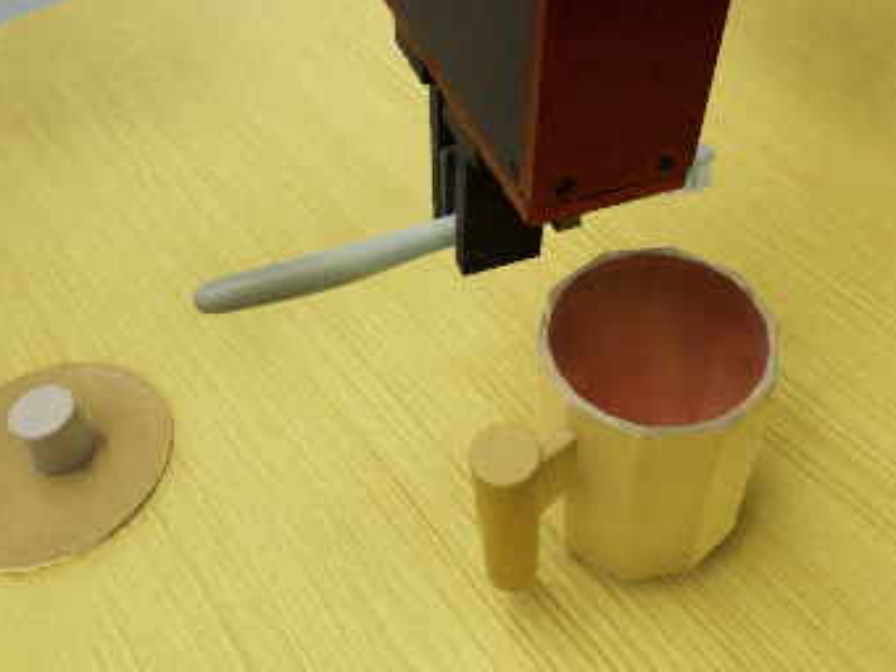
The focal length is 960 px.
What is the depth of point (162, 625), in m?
0.355
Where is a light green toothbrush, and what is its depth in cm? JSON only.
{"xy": [354, 262], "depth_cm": 30.6}
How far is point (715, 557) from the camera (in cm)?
37.0
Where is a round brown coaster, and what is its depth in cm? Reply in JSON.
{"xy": [14, 520], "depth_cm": 38.1}
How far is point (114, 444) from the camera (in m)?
0.404
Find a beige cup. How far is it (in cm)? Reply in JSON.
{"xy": [654, 404], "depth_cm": 40.1}
